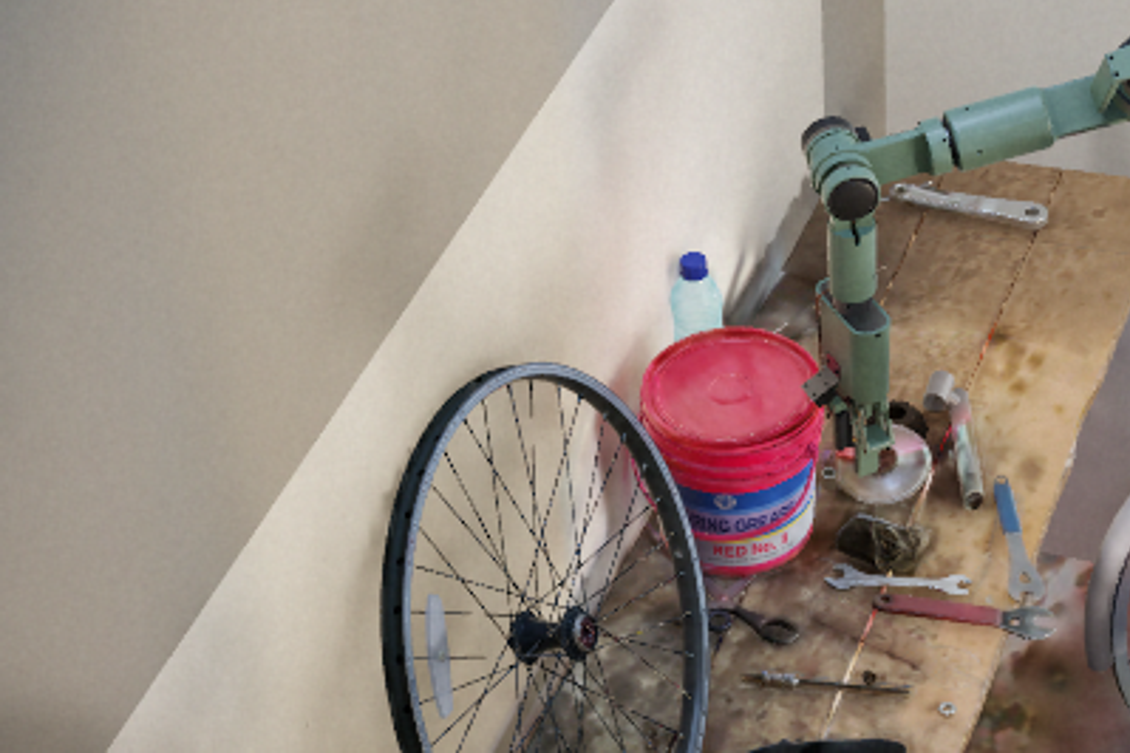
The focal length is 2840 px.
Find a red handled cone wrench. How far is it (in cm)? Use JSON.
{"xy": [924, 604], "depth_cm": 303.0}
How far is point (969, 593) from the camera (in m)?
3.051
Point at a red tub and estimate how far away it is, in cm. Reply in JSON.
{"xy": [717, 369], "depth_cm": 305.0}
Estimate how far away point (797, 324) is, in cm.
340.7
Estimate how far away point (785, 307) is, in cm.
343.2
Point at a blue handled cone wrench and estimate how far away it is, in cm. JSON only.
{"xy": [1026, 567], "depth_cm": 307.2}
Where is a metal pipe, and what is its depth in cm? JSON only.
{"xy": [969, 468], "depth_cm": 316.4}
